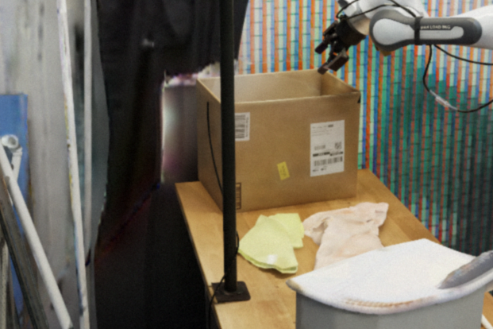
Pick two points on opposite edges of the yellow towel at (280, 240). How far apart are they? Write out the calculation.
Actual size ≈ 14.2 cm
Edges: (246, 233), (303, 246)
Size in pixels = √((303 - 246)² + (246 - 233)²) = 58 px
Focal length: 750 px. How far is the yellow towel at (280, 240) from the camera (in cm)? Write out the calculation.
Depth = focal length × actual size / size in pixels = 750 × 14.2 / 58 = 183.6 cm
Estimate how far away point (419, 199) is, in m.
2.643
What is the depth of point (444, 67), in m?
2.542
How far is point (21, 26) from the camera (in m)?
2.400
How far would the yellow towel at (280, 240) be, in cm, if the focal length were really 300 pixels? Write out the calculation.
Depth = focal length × actual size / size in pixels = 300 × 14.2 / 58 = 73.4 cm
